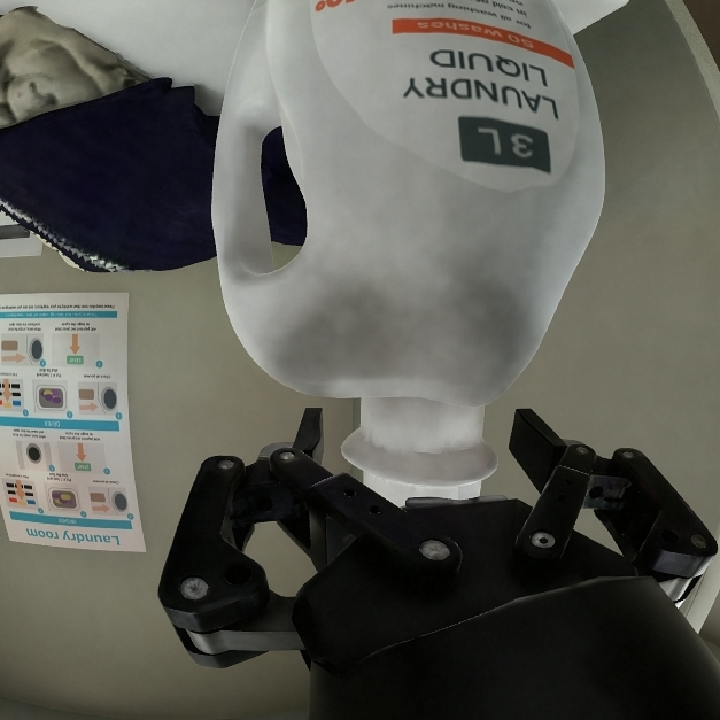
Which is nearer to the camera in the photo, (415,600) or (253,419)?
(415,600)

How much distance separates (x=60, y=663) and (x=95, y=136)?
4.374ft

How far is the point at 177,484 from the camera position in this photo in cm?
74.6

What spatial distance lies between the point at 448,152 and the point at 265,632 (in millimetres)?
136

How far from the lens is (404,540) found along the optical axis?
0.240 ft

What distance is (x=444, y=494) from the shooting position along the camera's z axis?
5.40 inches

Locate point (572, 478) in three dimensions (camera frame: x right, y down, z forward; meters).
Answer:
(0.061, 0.034, 0.092)

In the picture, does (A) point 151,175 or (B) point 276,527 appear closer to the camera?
(A) point 151,175

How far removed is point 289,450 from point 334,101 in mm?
119

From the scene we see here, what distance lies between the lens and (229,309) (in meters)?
0.139

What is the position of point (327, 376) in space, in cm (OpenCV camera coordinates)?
(-1.1, 0.6, 13.2)

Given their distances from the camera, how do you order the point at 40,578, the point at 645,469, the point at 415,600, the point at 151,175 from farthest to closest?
the point at 40,578
the point at 151,175
the point at 645,469
the point at 415,600

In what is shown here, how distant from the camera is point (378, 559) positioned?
76 millimetres

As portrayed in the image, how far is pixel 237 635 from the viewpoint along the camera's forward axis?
0.200 ft

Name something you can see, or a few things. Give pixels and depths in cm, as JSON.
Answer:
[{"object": "laundry detergent bottle", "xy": [436, 311], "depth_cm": 11.7}, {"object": "grey cloth", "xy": [69, 66], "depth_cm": 15.1}]

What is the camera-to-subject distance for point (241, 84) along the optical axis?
153 millimetres

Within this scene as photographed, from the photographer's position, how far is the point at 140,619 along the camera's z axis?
2.311 feet

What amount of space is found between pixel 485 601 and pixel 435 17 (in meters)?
0.179
